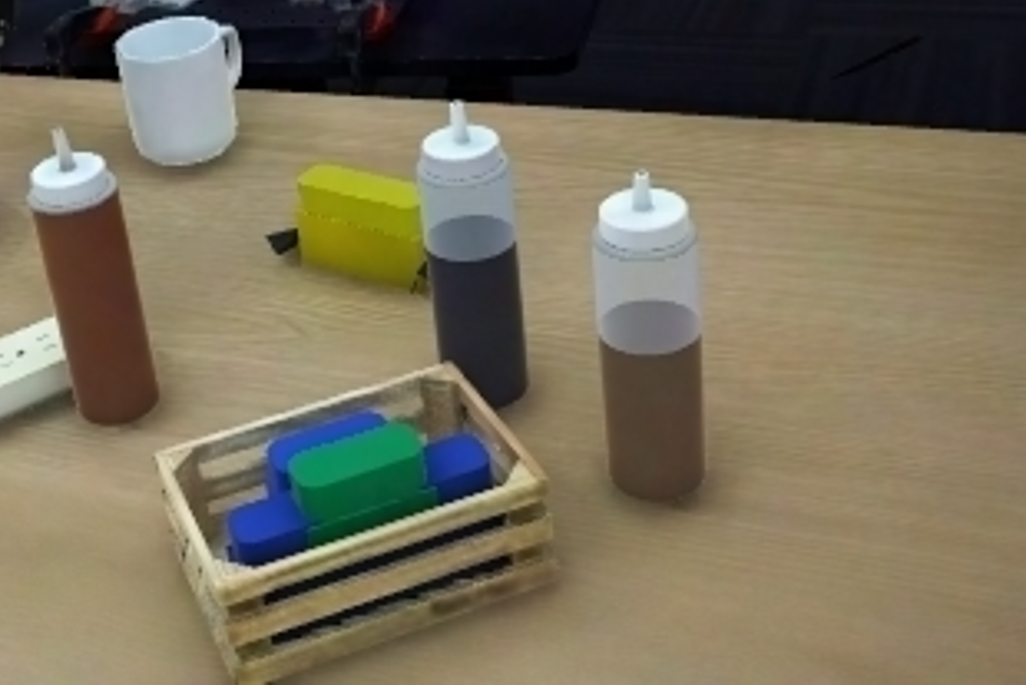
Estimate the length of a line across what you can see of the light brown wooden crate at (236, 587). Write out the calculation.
True span ≈ 16.7 cm
Edges: (187, 575), (534, 460)
Span in the image = √((534 − 187)² + (575 − 460)²) = 366 px
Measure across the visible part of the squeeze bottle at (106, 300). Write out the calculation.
True span ≈ 4.8 cm
Edges: (53, 312), (138, 293)
Span in the image = √((138 − 53)² + (312 − 293)²) = 87 px
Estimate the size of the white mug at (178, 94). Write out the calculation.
True span ≈ 11.5 cm
Edges: (178, 16), (178, 165)
Span in the image = 165 − 16 = 149 px
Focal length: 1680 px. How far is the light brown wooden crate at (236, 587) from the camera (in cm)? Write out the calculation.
Distance = focal length × true span ÷ span in the image = 1680 × 16.7 ÷ 366 = 76.7 cm
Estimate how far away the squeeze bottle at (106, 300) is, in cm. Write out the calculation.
Distance = focal length × true span ÷ span in the image = 1680 × 4.8 ÷ 87 = 92.7 cm
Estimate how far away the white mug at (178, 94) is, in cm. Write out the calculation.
Distance = focal length × true span ÷ span in the image = 1680 × 11.5 ÷ 149 = 129.7 cm
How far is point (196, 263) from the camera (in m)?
1.10
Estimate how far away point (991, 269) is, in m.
0.96
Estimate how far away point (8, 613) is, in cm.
81.5
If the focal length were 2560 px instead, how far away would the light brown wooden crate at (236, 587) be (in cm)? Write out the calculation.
Distance = focal length × true span ÷ span in the image = 2560 × 16.7 ÷ 366 = 116.8 cm
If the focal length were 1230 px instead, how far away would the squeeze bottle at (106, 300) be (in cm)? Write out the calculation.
Distance = focal length × true span ÷ span in the image = 1230 × 4.8 ÷ 87 = 67.9 cm
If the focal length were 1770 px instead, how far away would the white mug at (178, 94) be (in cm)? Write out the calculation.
Distance = focal length × true span ÷ span in the image = 1770 × 11.5 ÷ 149 = 136.6 cm
